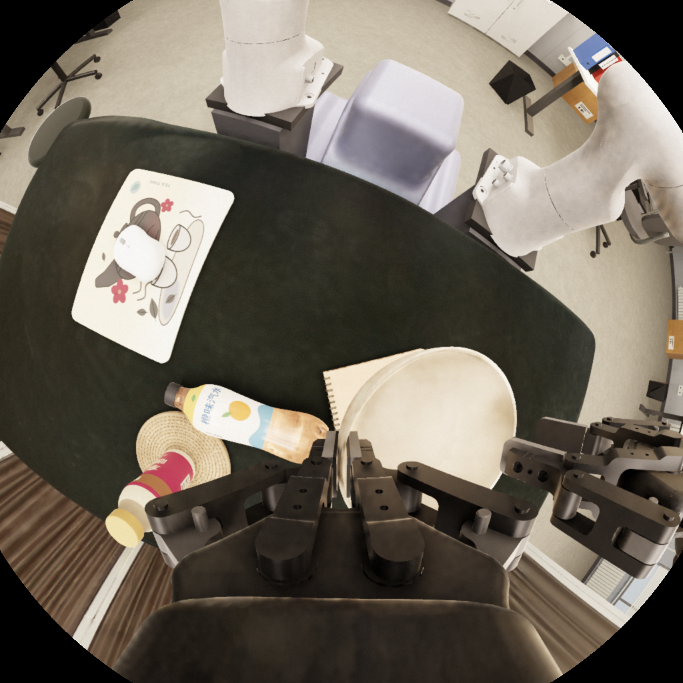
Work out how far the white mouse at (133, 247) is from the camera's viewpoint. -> Approximately 11.2 inches.
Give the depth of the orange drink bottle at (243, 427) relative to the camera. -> Approximately 11.7 inches.
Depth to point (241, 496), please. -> Approximately 3.2 inches.
